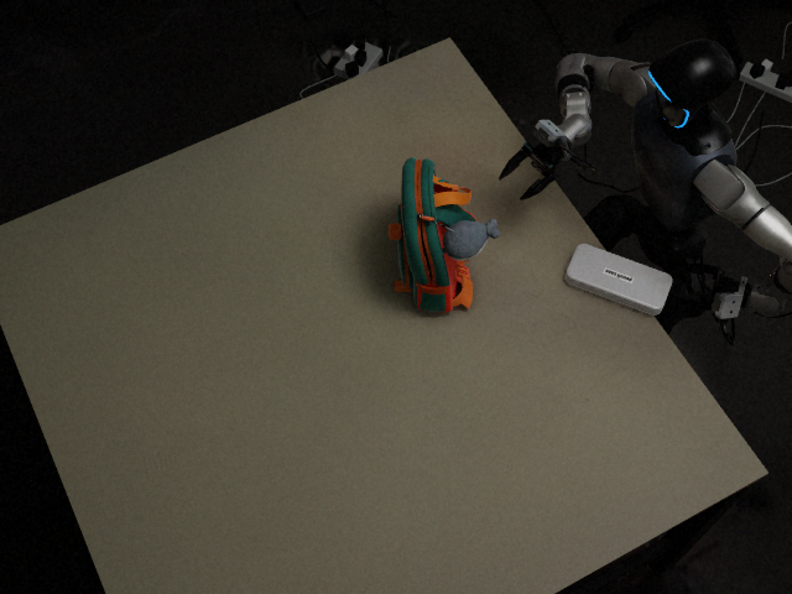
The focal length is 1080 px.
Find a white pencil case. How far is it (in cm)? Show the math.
Position in the image: (614, 281)
Endpoints: (570, 261), (666, 297)
Size in pixels = √((666 − 570)² + (297 − 261)²) = 103 px
Actual size ≈ 20.0 cm
Depth = focal length × actual size ÷ size in pixels = 1080 × 20.0 ÷ 103 = 209.7 cm
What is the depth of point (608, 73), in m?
2.122
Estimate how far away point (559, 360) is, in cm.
208.9
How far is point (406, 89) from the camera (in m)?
2.410
